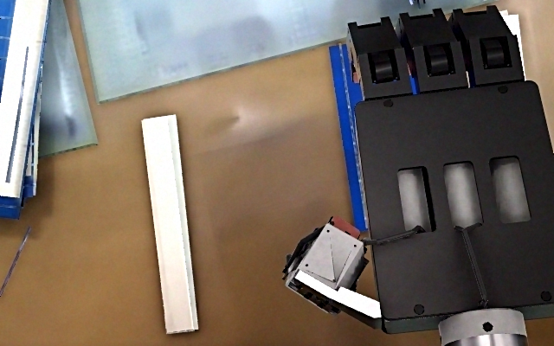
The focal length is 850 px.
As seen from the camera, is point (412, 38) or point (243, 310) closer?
point (412, 38)

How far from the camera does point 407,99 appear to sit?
0.495 meters

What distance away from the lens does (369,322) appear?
1.492 ft

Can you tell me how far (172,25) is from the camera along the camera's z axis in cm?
72.8

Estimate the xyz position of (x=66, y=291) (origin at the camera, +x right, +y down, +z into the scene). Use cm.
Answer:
(-17.8, 10.1, 71.7)

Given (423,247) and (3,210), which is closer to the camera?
(423,247)

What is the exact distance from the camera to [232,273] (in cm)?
70.2

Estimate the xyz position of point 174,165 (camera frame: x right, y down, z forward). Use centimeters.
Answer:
(-8.6, -0.6, 71.3)

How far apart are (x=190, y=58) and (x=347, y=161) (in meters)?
0.160

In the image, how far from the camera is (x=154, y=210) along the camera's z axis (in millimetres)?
709

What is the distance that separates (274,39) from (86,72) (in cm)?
16.7

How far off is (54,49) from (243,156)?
191 millimetres

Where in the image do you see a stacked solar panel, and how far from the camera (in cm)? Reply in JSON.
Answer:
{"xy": [28, 193], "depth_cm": 69.9}

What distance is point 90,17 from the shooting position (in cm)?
73.7

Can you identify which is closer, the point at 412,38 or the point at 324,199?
the point at 412,38

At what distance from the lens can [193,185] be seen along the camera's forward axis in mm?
714

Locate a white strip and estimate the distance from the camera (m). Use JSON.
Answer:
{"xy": [164, 225], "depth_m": 0.707}

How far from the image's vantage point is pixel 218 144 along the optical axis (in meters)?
0.715

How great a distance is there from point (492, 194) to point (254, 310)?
0.286m
